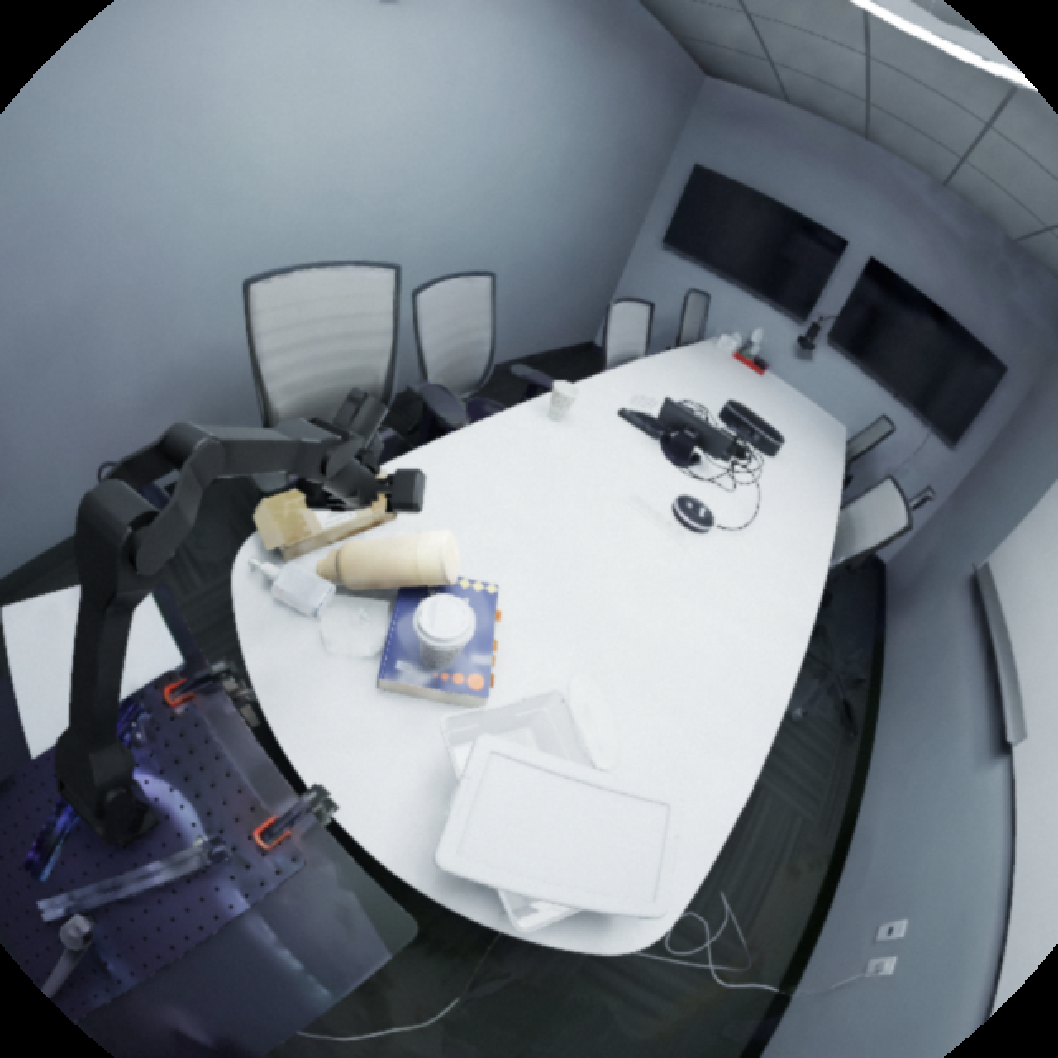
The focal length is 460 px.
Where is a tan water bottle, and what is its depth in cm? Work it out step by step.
Location: (407, 564)
Endpoints: (335, 565), (459, 556)
Size in pixels = √((459 - 335)² + (565 - 556)²) = 124 px
Physical size ≈ 22.0 cm
Depth = focal length × physical size / size in pixels = 460 × 22.0 / 124 = 81.6 cm
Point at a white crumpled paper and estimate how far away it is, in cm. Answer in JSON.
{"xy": [357, 615], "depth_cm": 78.3}
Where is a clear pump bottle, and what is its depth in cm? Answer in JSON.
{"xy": [306, 586], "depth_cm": 74.4}
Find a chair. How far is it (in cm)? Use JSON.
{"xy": [635, 331], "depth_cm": 207.2}
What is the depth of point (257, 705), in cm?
122.9
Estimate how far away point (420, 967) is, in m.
0.840
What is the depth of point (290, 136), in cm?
100.6
